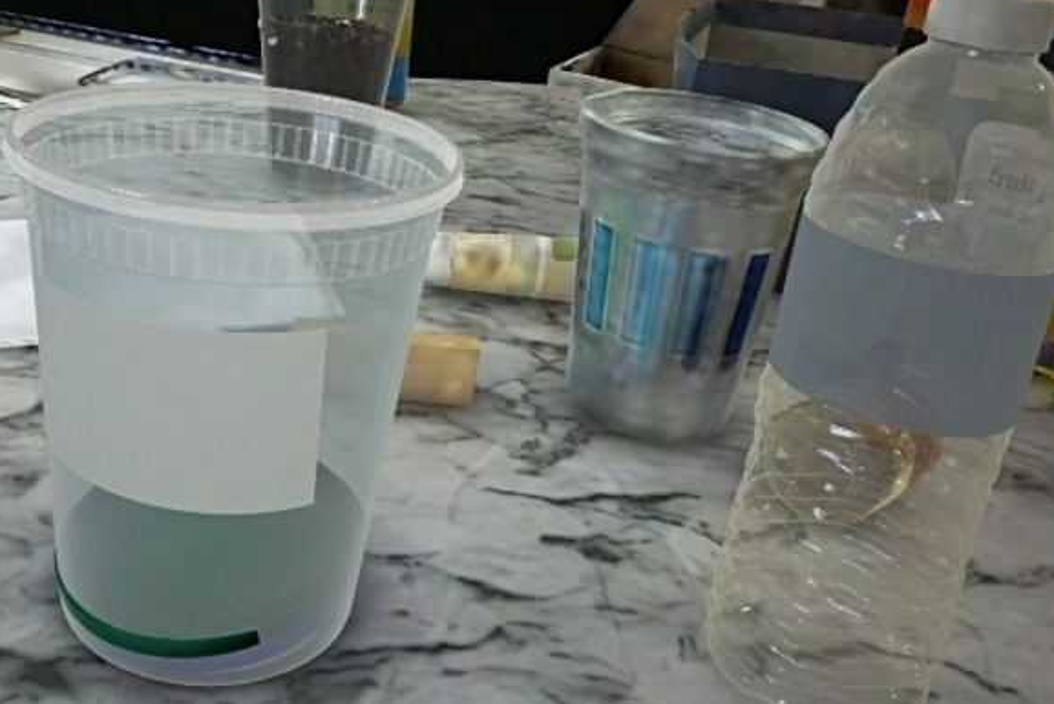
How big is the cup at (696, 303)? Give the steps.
Actual size ≈ 14.4 cm
Endpoints: (691, 440), (705, 95)
Size in the image = √((705 − 691)² + (440 − 95)²) = 345 px
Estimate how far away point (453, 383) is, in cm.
49.4
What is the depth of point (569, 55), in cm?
138.6
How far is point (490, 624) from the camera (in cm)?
36.6
